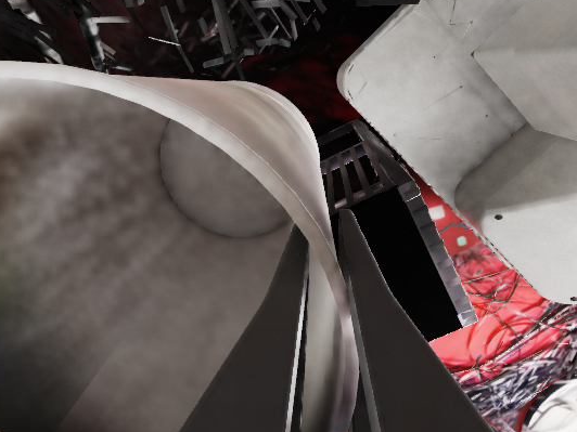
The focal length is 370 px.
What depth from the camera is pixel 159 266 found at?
23.9 cm

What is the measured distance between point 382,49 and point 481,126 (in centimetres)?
20.7

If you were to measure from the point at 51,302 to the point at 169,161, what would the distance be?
0.126 meters

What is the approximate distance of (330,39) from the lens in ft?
2.493

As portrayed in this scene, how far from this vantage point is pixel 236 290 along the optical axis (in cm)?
23.2

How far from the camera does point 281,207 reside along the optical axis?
28.2 centimetres

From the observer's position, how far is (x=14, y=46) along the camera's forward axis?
2.702ft

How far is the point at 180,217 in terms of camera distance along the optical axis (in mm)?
286

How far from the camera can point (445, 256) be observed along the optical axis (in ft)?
1.269

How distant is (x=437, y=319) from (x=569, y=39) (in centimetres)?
30.5

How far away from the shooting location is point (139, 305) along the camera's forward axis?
0.210 meters

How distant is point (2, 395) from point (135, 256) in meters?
0.091

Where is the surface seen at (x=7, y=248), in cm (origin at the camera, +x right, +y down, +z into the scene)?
(-10.9, 0.9, 16.0)

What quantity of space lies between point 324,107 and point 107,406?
74.9 centimetres

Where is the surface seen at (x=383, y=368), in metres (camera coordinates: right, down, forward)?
(0.016, 0.023, 0.063)

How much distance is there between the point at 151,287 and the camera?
223mm

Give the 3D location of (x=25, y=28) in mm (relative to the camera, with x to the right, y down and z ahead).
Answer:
(-295, -219, 417)
